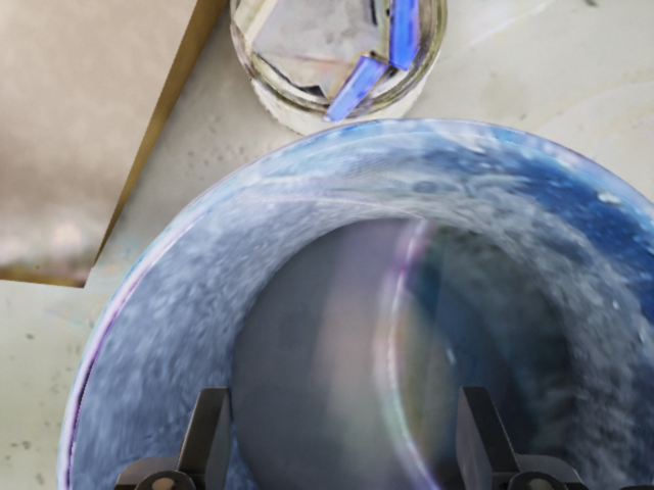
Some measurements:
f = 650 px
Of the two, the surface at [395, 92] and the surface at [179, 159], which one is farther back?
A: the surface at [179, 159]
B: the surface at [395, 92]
A: the surface at [179, 159]
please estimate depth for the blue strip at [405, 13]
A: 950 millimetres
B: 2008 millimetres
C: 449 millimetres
C: 449 millimetres
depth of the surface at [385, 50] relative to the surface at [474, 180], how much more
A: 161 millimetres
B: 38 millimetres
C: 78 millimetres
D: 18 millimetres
A: 161 millimetres
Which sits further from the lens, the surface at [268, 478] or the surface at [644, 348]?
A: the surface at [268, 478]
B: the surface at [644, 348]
A: the surface at [268, 478]
